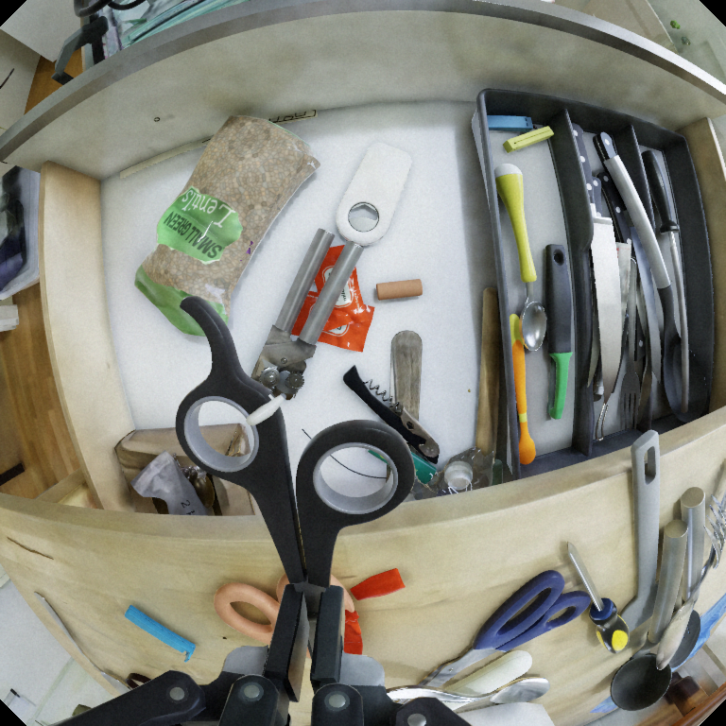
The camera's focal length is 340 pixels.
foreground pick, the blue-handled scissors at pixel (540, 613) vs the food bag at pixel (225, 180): The blue-handled scissors.
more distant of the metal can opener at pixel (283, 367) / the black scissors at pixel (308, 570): The metal can opener.
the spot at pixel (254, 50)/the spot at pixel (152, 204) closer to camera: The spot at pixel (254, 50).
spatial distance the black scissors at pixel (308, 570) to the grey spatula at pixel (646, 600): 314 millimeters.
